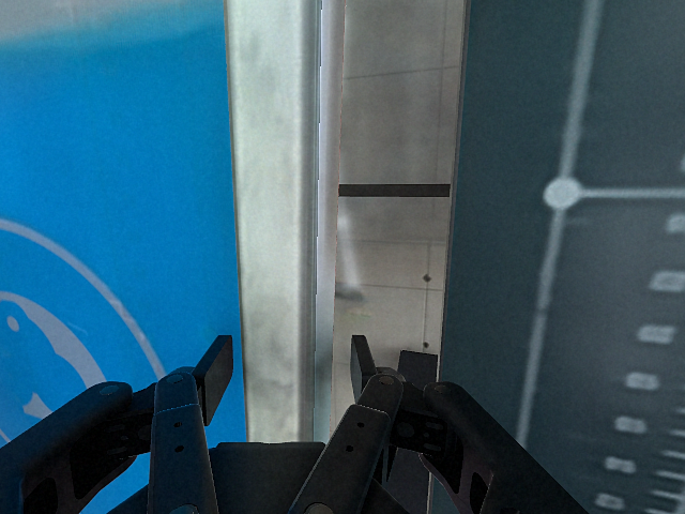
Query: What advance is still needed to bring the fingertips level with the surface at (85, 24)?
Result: 1.9 cm
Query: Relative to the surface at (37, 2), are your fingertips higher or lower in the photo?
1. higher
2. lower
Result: 2. lower
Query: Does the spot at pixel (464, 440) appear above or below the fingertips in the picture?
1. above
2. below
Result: 2. below
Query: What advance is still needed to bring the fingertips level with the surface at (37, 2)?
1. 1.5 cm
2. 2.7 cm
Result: 2. 2.7 cm
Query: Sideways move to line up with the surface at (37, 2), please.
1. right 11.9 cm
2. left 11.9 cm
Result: 2. left 11.9 cm
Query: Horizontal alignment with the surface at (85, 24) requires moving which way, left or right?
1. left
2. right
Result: 1. left
